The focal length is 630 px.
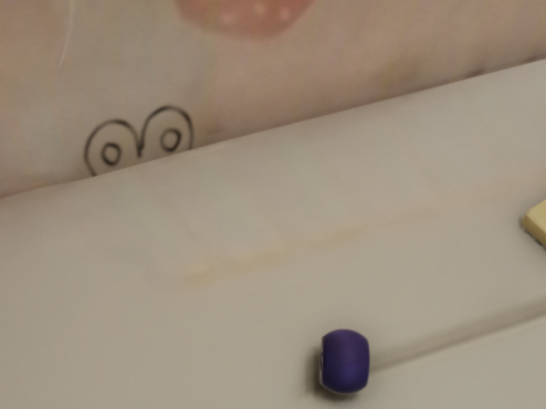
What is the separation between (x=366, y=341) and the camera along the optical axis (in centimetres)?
27.0

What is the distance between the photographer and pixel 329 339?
269 mm

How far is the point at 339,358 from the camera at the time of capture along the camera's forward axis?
0.261 metres

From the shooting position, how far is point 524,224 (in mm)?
339
